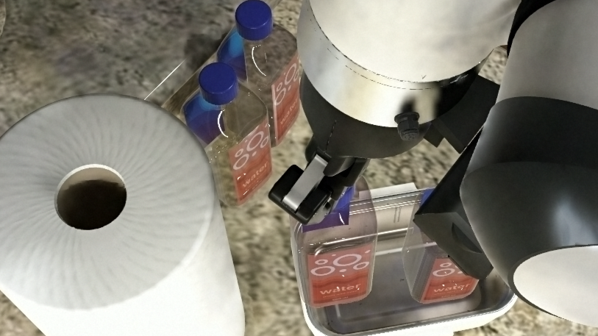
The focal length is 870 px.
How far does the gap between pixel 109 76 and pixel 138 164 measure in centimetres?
24.7

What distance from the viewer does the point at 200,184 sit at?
53.4 centimetres

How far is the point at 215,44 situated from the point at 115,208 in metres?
0.24

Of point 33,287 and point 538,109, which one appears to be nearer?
point 538,109

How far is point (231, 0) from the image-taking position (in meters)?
0.80

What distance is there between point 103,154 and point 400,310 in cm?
34.1

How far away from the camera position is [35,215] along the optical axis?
52.6 centimetres

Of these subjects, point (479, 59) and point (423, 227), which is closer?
point (479, 59)

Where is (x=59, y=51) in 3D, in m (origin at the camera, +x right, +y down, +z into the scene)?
(-0.211, -0.102, 0.778)

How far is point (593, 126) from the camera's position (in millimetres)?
252

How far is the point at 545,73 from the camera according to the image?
276 mm

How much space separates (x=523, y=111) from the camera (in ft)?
0.90

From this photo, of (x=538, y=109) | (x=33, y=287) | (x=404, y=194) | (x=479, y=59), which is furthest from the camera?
(x=404, y=194)

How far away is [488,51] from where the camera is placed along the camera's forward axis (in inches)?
14.18

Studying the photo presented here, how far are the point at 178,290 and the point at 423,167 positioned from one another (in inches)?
14.98

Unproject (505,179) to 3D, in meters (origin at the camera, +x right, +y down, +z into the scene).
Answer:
(0.064, 0.004, 0.266)

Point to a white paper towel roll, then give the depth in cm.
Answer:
[61,190], 53.9 cm

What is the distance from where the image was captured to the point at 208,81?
68.6 centimetres
